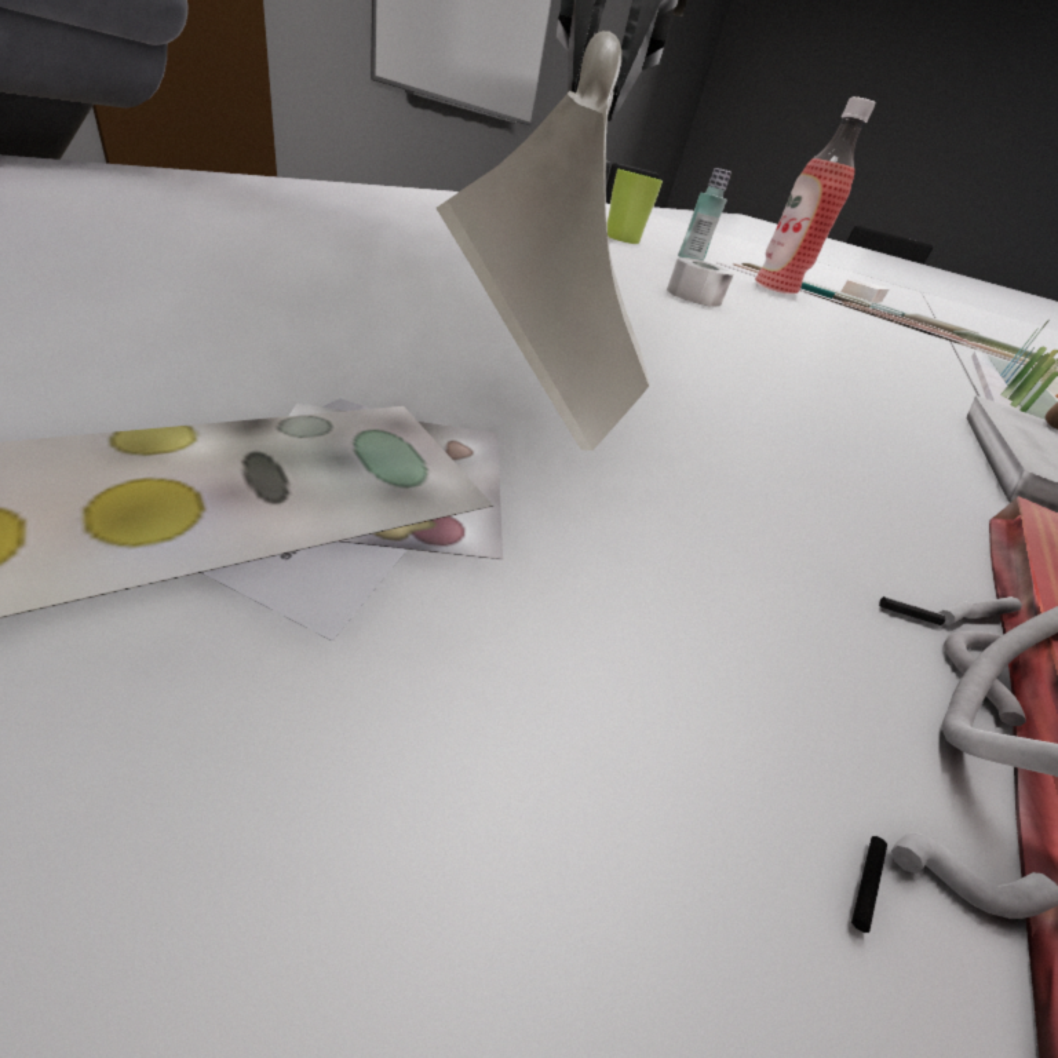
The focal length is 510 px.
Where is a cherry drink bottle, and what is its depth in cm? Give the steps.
Position in the image: (799, 255)
Edge pixels: (790, 192), (837, 215)
Size in the image = √((837 − 790)² + (215 − 192)²) = 52 px
True size ≈ 6.8 cm
Depth = focal length × true size ÷ size in the image = 510 × 6.8 ÷ 52 = 66.7 cm
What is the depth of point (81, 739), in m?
0.094
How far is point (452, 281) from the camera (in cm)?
40.8
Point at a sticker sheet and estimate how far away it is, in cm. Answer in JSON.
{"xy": [189, 489], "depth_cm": 14.3}
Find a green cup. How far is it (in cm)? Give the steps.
Position in the image: (634, 188)
Edge pixels: (610, 202), (651, 213)
Size in the image = √((651 − 610)² + (213 − 202)²) = 42 px
True size ≈ 6.7 cm
Depth = focal length × true size ÷ size in the image = 510 × 6.7 ÷ 42 = 81.4 cm
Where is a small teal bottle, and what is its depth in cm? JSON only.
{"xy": [711, 207], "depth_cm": 74.7}
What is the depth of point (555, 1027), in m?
0.077
